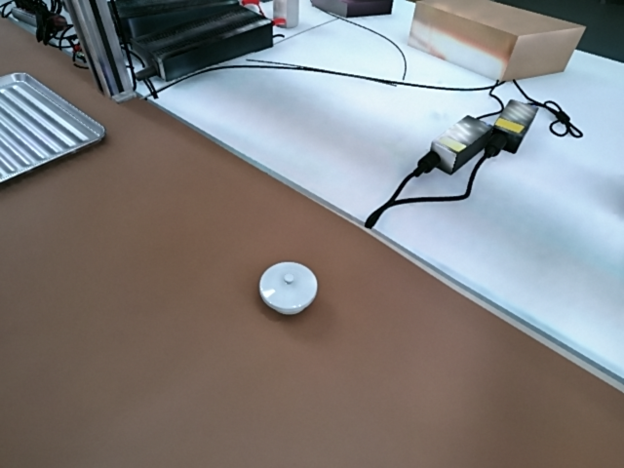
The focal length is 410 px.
- estimated depth of the power brick located at (459, 150) (millimetres): 513
- nearest to cam (the point at (401, 186)|the small carton located at (443, 28)): point at (401, 186)
- the point at (145, 414) distance from viewpoint (millimetres): 311
